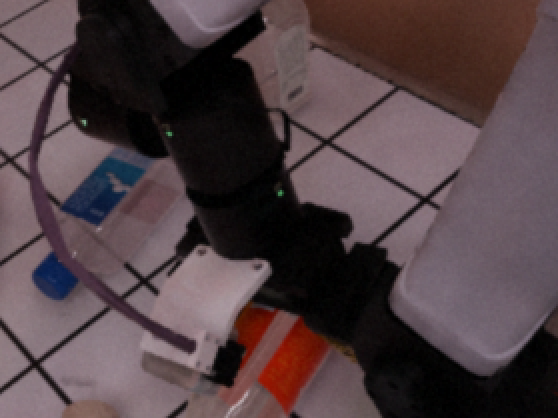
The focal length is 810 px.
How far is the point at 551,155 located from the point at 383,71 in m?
0.580

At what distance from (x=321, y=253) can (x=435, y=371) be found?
0.343ft

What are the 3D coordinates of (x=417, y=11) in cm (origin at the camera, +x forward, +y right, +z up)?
(76.7, 12.6, 18.4)

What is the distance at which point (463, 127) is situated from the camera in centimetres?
69.5

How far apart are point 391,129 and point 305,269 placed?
0.280 metres

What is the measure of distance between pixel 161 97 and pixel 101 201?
23.4 cm

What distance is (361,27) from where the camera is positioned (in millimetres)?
836

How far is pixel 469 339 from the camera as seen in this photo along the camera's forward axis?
348mm

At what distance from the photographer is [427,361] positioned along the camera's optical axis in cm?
37.3

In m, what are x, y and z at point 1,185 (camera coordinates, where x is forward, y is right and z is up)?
(0.688, -0.244, 0.021)

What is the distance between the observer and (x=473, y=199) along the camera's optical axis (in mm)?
303

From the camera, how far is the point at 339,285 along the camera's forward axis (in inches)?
17.80

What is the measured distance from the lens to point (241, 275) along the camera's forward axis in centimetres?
44.6

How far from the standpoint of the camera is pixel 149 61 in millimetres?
360

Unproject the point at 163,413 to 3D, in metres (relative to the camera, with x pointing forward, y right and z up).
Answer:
(0.533, -0.076, -0.133)

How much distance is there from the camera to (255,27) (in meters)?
0.405
